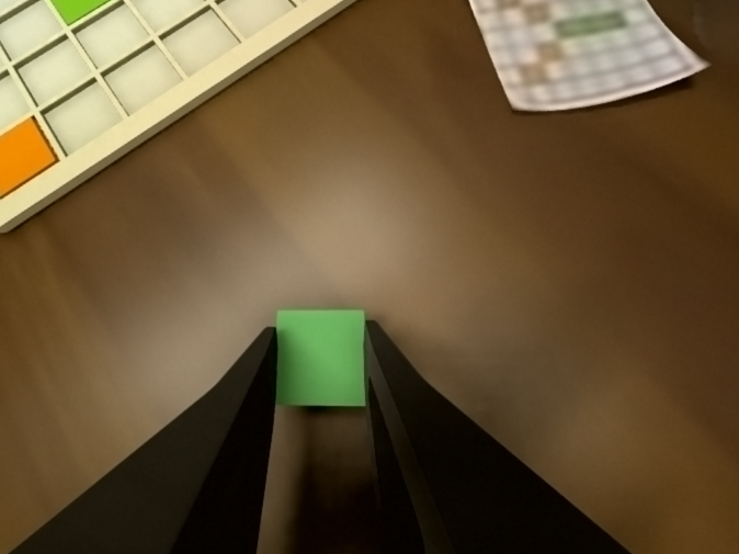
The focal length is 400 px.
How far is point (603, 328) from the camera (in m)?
0.134
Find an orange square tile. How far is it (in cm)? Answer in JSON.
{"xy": [20, 143], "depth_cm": 16.5}
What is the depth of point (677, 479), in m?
0.121
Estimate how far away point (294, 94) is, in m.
0.168
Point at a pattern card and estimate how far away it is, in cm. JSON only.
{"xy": [550, 21], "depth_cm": 16.8}
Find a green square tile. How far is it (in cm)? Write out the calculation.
Pixel: (326, 374)
Edges: (320, 309), (320, 405)
Span in the image = 405 - 309 = 96 px
Real span ≈ 2.6 cm
Depth = focal length * real span / span in the image = 400 * 2.6 / 96 = 10.8 cm
